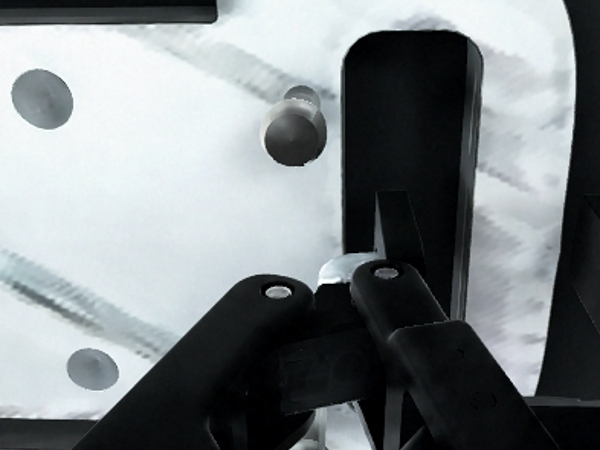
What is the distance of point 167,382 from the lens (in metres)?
0.098

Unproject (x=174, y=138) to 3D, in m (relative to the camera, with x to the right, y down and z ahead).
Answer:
(-0.027, -0.019, 0.158)

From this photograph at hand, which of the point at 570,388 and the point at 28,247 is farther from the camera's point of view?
the point at 570,388

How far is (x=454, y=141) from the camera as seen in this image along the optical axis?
17.6cm

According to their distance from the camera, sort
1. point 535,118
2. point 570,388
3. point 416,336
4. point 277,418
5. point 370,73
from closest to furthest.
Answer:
point 416,336 < point 277,418 < point 535,118 < point 370,73 < point 570,388

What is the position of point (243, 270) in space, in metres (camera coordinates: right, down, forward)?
(-0.013, 0.011, 0.170)

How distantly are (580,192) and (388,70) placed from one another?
0.186 ft

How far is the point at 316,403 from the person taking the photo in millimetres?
123

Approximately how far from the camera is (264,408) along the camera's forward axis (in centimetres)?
12.3

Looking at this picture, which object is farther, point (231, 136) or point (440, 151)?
point (440, 151)

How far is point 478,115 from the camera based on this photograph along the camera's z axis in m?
0.151

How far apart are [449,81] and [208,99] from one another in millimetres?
57

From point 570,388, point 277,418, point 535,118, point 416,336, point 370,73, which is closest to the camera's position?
point 416,336

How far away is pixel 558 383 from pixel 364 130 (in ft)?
0.301

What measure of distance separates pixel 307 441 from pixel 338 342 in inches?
2.23

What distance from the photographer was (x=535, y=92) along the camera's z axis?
148 mm

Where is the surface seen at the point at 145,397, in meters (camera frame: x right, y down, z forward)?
(-0.020, 0.022, 0.095)

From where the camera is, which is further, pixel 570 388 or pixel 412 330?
pixel 570 388

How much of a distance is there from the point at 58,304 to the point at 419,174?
0.093m

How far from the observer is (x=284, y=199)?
162 mm

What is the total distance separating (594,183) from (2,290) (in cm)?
14.6

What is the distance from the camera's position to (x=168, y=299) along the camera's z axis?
17.5 centimetres

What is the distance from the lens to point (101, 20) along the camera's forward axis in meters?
0.151
